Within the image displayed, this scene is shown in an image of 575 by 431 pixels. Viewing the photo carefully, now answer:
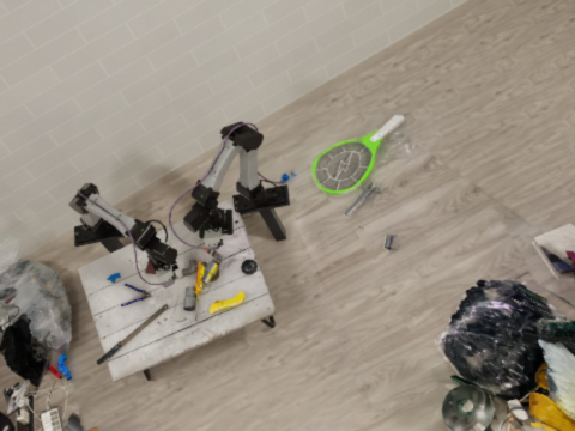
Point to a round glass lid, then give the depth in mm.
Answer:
(465, 411), 3638 mm

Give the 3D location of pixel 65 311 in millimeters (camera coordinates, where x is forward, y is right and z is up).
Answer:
(4235, -850, -369)

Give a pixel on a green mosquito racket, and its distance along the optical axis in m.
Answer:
(339, 162), 4.381 m

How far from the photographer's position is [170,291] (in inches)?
155.83

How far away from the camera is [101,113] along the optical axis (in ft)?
13.376

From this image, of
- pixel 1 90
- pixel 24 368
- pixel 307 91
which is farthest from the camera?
pixel 307 91

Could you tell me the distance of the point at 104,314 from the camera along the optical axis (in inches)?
156.66

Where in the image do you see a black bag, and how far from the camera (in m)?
[16, 335], 4.212 m

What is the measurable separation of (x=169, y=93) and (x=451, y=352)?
142.5 centimetres

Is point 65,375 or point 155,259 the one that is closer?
point 155,259

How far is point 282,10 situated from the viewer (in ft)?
13.452

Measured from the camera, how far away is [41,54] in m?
3.708

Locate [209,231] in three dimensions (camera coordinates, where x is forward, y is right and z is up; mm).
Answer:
(3834, -273, -56)

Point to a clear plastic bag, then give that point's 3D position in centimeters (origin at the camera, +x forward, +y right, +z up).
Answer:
(47,286), at (427.7, -92.7, -27.5)

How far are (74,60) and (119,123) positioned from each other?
16.73 inches

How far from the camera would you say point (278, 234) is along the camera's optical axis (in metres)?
4.254

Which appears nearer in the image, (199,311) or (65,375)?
(199,311)

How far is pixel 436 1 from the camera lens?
4.507 meters

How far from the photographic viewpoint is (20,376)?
4230 mm

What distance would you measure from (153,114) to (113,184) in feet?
1.299

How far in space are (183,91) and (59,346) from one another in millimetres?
1084
